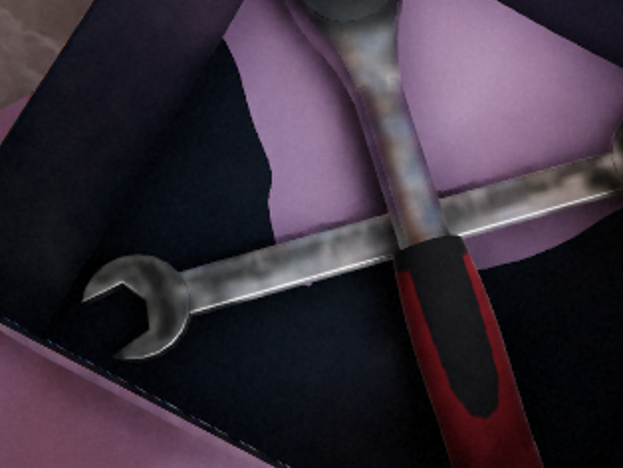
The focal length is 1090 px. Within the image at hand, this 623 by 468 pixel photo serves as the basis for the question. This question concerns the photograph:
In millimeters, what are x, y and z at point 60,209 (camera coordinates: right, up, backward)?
(-49, 5, -219)

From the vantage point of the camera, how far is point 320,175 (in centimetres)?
25.4

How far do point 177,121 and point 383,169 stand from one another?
0.171 feet

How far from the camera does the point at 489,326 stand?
0.225 meters

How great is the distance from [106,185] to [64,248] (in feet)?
0.054

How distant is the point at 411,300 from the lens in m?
0.229

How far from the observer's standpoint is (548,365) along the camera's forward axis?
24.3 centimetres

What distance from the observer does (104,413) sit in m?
0.242

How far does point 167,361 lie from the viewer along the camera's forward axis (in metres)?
0.243

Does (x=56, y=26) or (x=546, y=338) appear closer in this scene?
(x=546, y=338)

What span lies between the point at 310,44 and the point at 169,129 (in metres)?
0.039

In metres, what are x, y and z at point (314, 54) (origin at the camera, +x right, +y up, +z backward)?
(0.001, 0.043, -0.261)

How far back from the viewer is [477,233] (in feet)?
0.805

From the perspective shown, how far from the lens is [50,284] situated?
235 millimetres

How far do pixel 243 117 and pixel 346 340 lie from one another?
0.191ft

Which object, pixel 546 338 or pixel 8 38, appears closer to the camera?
pixel 546 338

